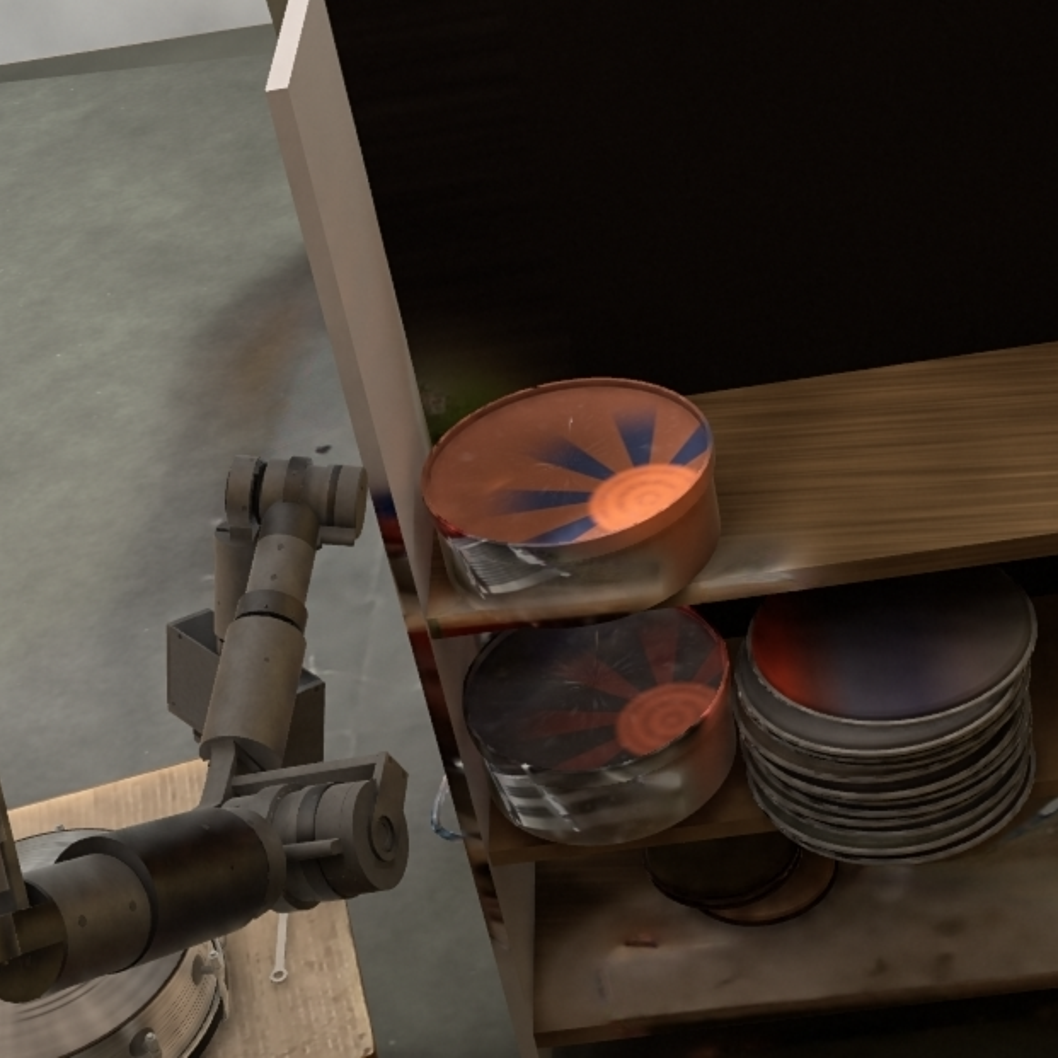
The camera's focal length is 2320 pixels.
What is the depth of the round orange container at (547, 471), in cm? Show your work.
Real span ≈ 23.2 cm
Opposite edges: (436, 531), (713, 475)
Span in pixels = √((713 − 436)² + (531 − 475)²) = 283 px
Depth = focal length × real span / span in pixels = 2320 × 23.2 / 283 = 190.2 cm
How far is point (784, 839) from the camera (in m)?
2.306
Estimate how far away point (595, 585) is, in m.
1.874
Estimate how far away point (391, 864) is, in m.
1.544
